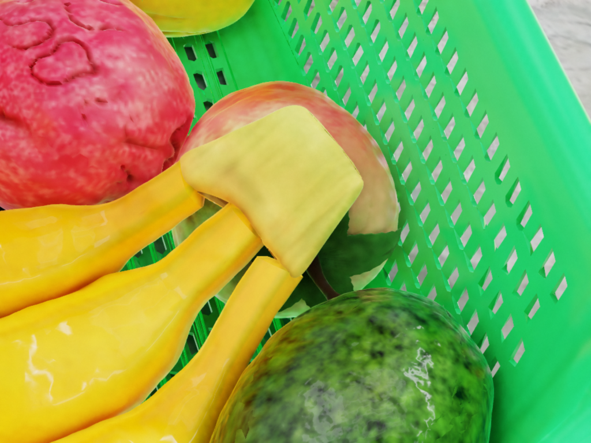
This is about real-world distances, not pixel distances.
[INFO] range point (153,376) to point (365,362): 0.061 meters
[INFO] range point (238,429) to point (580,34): 0.231 meters
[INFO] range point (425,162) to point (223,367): 0.080 meters
